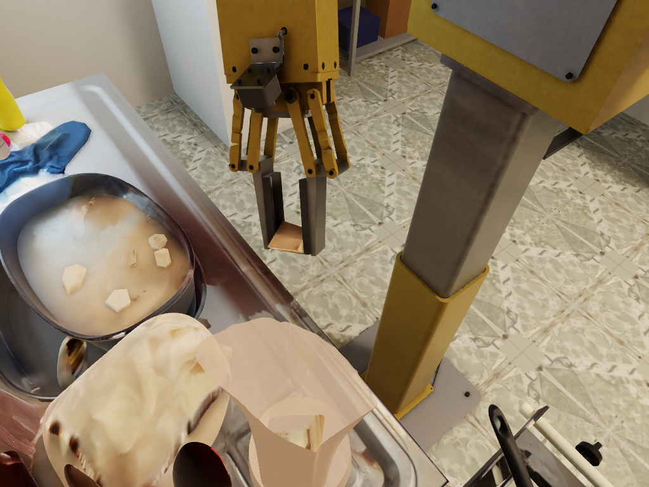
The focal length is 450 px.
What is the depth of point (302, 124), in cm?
35.1
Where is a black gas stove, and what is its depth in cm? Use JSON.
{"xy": [541, 468], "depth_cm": 70.6}
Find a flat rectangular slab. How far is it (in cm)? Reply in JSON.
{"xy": [288, 233], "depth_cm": 40.4}
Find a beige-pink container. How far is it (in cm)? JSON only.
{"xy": [303, 373], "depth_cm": 54.9}
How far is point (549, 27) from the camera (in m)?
0.512
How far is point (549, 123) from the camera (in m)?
0.677
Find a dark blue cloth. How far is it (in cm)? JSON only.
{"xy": [42, 153], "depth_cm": 96.4}
